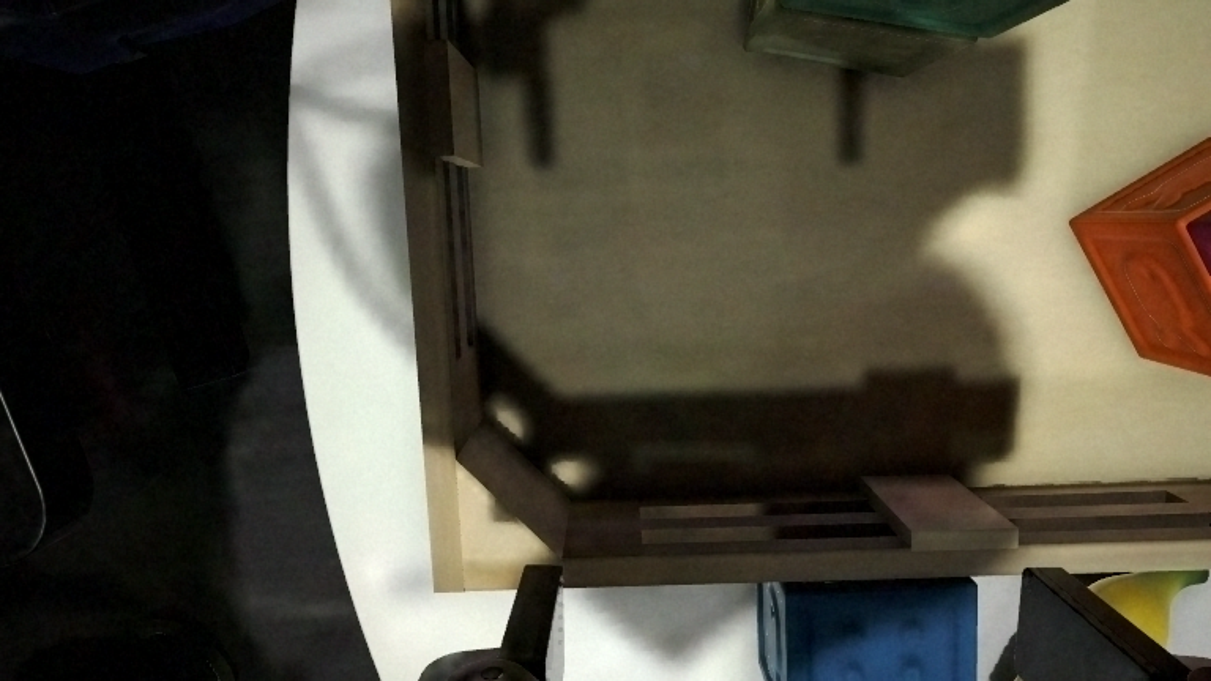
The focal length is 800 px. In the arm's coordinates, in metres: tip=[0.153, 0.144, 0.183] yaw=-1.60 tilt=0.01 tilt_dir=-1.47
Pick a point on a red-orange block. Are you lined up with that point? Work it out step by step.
Red-orange block: pixel (1148, 238)
Spot straight below the gripper: (712, 438)
Offset right in the image ~ 0.116 m
Offset up in the image ~ 0.067 m
Image right, in the arm's axes = (cos(yaw), sin(yaw)) = (cos(-1.60), sin(-1.60)) = (-0.029, -1.000)
Image up, in the arm's axes = (-sin(yaw), cos(yaw)) = (1.000, -0.029)
Move = offset right * image right + offset up * image up = 0.116 * (-0.029, -1.000) + 0.067 * (1.000, -0.029) = (0.064, -0.118) m
Goal = tip + move = (0.153, 0.144) + (0.064, -0.118) = (0.217, 0.026) m
Distance to move = sqrt(0.064**2 + (-0.118)**2) = 0.134 m
Lined up (within 0.02 m)? 0.134 >= 0.02, so no
